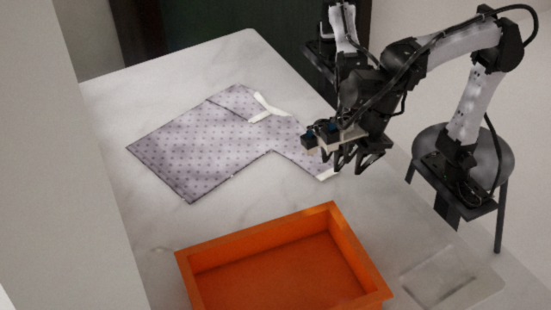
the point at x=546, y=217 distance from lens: 2.4 metres
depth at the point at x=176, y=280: 1.4 metres
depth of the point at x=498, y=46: 1.3 metres
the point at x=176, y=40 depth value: 2.4 metres
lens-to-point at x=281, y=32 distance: 2.7 metres
